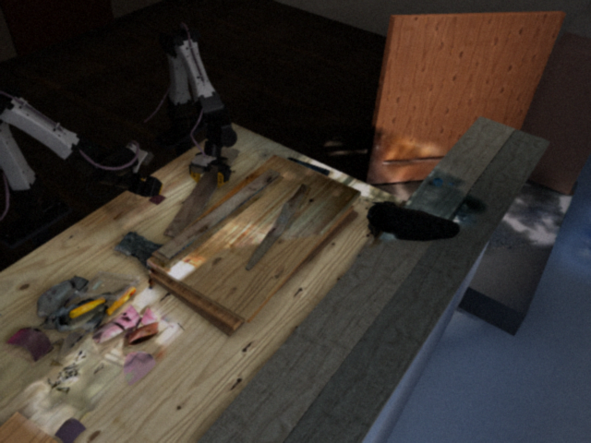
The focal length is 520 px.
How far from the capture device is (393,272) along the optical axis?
4.691 ft

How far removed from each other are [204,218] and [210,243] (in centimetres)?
9.0

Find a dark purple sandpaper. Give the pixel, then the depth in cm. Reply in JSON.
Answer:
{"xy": [70, 425], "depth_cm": 112.1}

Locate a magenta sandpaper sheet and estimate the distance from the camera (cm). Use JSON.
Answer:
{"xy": [38, 345], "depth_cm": 125.3}

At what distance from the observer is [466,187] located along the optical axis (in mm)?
1715

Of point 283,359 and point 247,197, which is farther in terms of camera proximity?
point 247,197

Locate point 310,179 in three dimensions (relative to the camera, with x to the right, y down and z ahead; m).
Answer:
(0.049, -0.134, 1.666)

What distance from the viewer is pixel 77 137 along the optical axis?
1.380 m

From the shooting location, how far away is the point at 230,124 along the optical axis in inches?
62.58

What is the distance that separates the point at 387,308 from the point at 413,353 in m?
0.137

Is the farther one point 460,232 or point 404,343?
point 460,232

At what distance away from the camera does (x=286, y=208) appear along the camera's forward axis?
5.076 feet

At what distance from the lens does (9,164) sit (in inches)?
54.89

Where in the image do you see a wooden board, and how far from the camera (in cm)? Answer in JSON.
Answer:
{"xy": [324, 202], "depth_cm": 158.8}

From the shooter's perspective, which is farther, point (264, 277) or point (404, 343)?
point (264, 277)

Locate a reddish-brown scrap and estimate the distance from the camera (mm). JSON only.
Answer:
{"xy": [143, 331], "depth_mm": 1275}

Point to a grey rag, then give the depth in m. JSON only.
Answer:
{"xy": [69, 293], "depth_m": 1.356}

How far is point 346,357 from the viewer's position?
122.9cm

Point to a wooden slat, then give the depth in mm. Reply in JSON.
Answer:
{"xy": [198, 229], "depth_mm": 1460}

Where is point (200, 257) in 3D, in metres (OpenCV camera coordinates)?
(-0.254, 0.098, 1.400)

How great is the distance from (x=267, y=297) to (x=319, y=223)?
0.993ft

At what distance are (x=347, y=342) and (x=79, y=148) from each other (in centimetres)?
85.1

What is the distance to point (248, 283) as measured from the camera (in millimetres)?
1343
